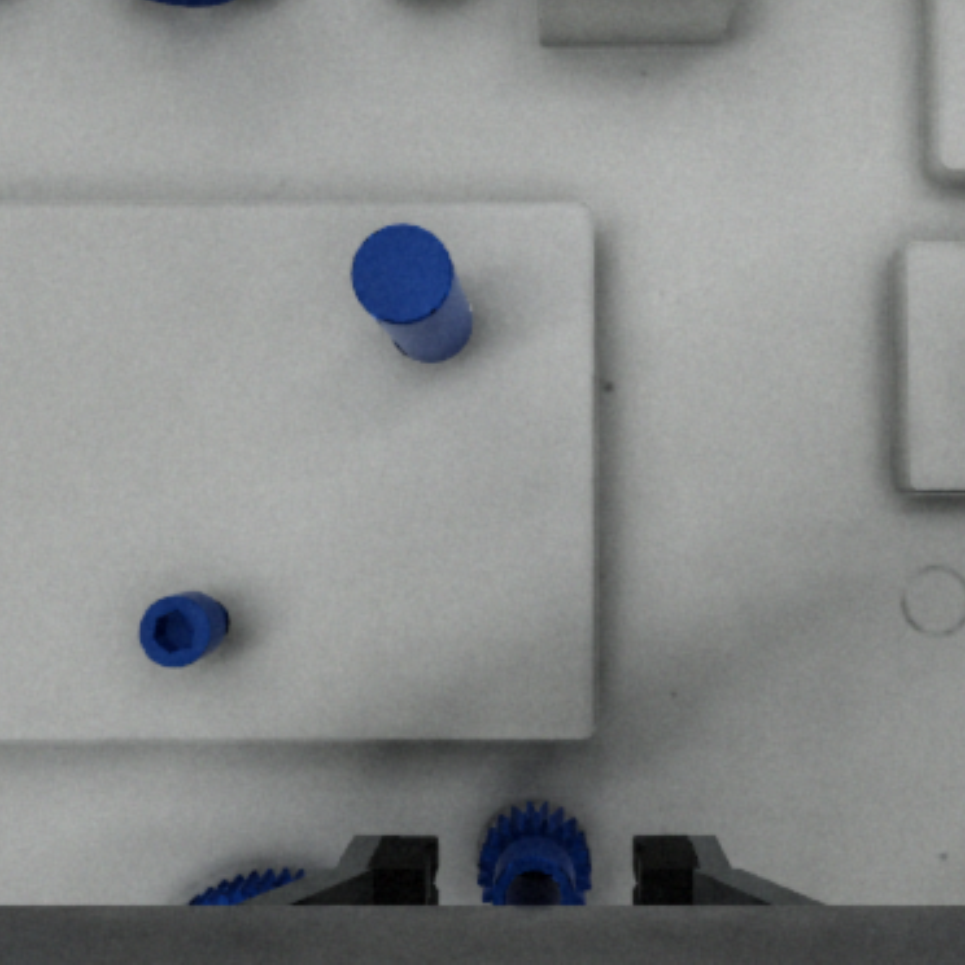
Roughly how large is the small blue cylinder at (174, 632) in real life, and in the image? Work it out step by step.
True span: about 1.8 cm
Edge pixels: (143, 648), (225, 607)
Apparent span = sqrt((225 - 143)^2 + (648 - 607)^2) = 92 px
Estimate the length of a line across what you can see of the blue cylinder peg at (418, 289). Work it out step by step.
True span: about 1.6 cm
Edge pixels: (381, 326), (451, 257)
Apparent span = sqrt((451 - 381)^2 + (326 - 257)^2) = 98 px
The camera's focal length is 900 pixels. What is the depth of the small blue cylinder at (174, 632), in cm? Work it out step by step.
Depth = focal length * true span / apparent span = 900 * 1.8 / 92 = 17.6 cm
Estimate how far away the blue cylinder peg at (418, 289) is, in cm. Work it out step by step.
Depth = focal length * true span / apparent span = 900 * 1.6 / 98 = 14.7 cm
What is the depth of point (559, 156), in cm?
19.2
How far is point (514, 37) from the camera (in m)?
0.193
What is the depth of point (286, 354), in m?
0.177
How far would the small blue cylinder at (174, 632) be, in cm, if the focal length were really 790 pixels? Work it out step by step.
Depth = focal length * true span / apparent span = 790 * 1.8 / 92 = 15.5 cm
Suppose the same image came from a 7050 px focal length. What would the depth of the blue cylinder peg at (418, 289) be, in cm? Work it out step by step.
Depth = focal length * true span / apparent span = 7050 * 1.6 / 98 = 115.1 cm
